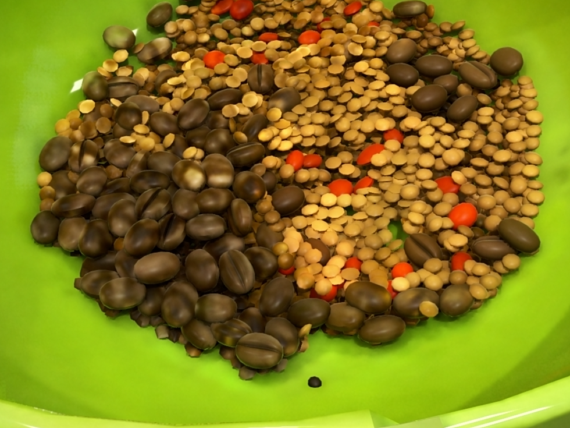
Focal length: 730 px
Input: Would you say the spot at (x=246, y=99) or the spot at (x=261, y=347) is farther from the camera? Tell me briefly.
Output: It would be the spot at (x=246, y=99).
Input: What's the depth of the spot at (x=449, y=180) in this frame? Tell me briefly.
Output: Depth: 17.7 centimeters.
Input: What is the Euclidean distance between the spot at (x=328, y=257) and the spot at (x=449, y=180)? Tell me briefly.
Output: About 3.5 centimeters.
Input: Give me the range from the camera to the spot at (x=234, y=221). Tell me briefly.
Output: Somewhere near 17.1 centimeters.
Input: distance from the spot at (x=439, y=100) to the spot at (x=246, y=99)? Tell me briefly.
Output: Around 4.9 centimeters.
